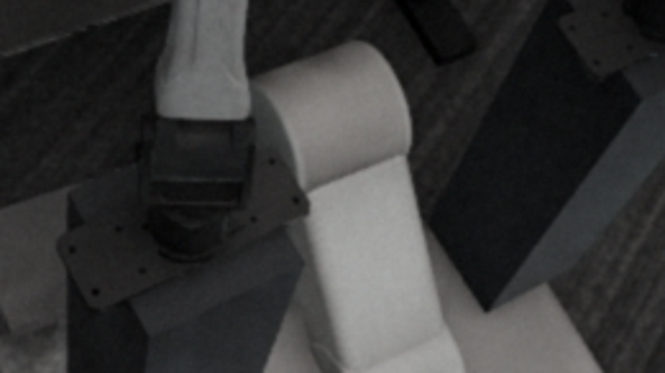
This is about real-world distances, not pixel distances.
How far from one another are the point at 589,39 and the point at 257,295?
0.398m

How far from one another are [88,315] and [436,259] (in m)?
0.596

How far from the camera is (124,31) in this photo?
2.025 meters

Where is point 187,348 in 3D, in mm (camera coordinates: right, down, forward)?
(-119, 134, 1100)

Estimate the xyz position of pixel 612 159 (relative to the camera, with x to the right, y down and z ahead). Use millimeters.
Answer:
(281, -27, 1337)

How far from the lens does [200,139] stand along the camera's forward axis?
0.954m

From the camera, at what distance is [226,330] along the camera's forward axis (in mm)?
1116

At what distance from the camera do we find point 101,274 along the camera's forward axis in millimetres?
1032

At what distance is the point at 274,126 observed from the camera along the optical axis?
1426 millimetres

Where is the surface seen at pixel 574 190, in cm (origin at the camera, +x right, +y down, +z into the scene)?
(24.8, 0.4, 136.9)

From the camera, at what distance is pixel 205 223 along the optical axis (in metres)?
1.004

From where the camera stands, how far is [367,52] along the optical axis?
1.465m

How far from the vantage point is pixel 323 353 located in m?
1.556

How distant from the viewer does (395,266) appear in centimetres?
151.1
